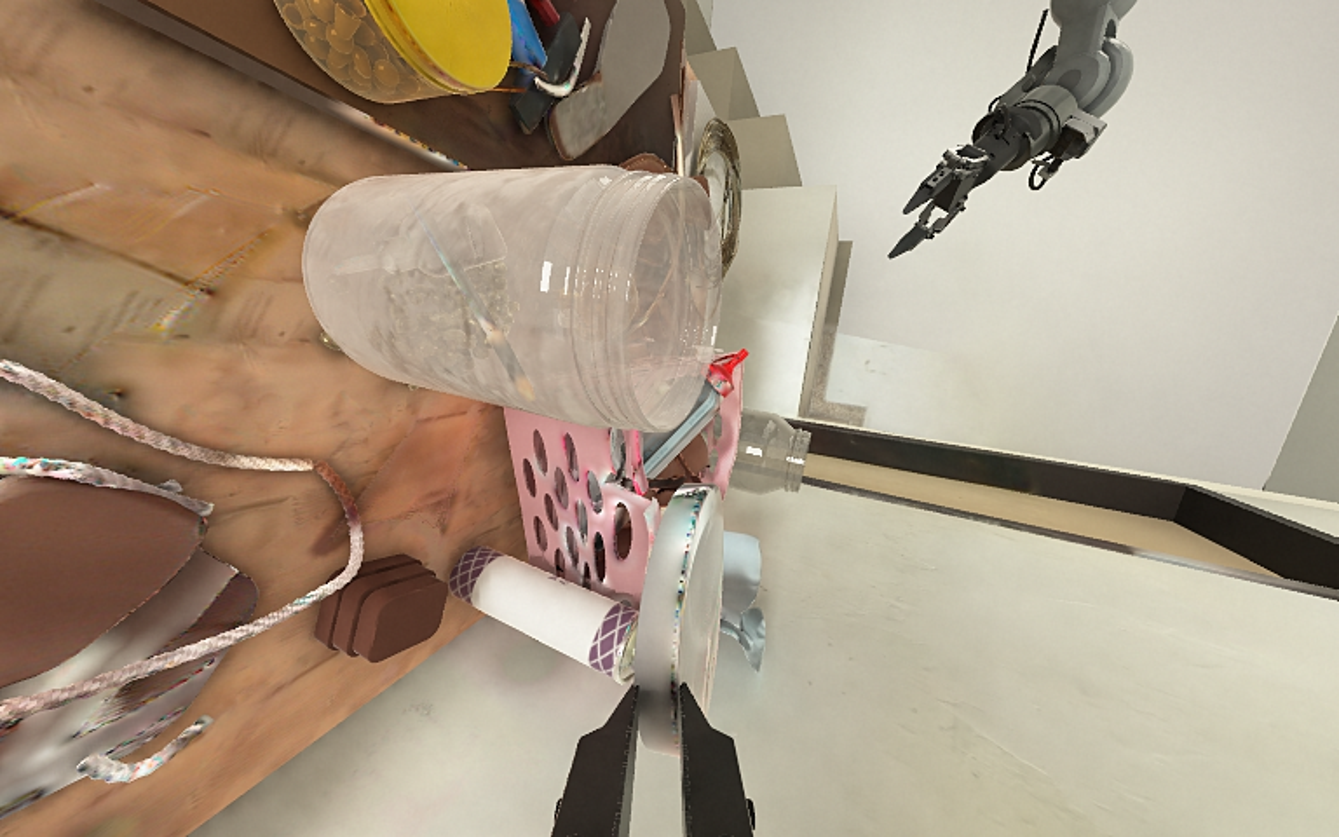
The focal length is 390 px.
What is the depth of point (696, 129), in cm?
56.3
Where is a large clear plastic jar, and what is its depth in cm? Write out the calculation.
Pixel: (408, 253)
Opposite edges: (496, 404), (525, 169)
Size in pixels = sqrt((525 - 496)^2 + (404 - 169)^2) = 237 px
True size: about 10.5 cm
Depth = focal length * true size / size in pixels = 390 * 10.5 / 237 = 17.3 cm
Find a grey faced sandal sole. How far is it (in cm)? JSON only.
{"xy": [633, 34], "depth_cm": 35.5}
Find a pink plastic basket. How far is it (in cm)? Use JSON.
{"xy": [632, 569], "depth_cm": 31.5}
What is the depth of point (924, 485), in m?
1.282
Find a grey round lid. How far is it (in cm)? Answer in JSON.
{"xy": [684, 551], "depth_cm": 13.9}
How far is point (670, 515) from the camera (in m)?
0.154
